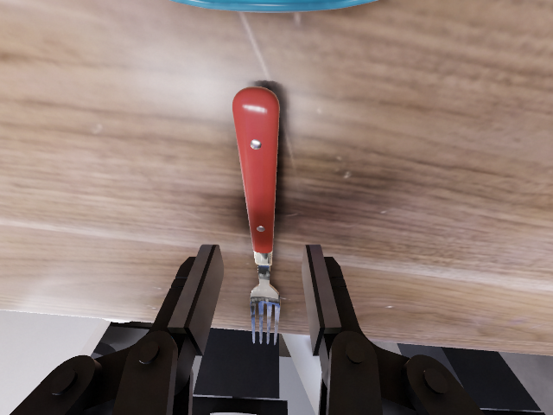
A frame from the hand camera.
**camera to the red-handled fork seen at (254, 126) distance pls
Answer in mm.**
77 mm, roughly.

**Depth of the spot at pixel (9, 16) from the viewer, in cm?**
Close to 7.1 cm.

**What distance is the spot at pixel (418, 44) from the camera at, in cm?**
About 7.5 cm.

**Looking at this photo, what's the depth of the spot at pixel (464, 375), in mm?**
Roughly 425 mm from the viewpoint.

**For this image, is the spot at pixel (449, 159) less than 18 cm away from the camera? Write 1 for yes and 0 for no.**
1

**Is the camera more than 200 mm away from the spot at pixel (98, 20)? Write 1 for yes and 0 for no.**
0

